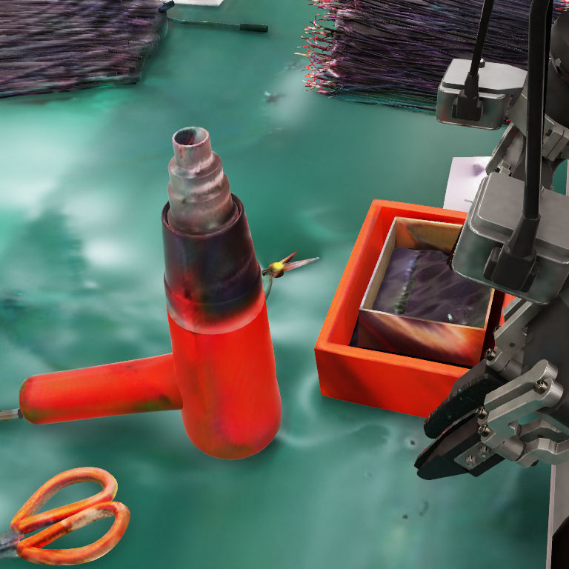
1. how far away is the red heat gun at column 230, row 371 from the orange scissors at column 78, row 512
About 14.4 cm
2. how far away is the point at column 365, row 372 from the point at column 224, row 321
About 13.5 cm
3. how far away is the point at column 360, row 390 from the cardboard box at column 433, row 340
About 6.5 cm
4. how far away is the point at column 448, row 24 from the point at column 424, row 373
About 52.2 cm
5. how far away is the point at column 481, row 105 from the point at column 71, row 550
About 37.9 cm
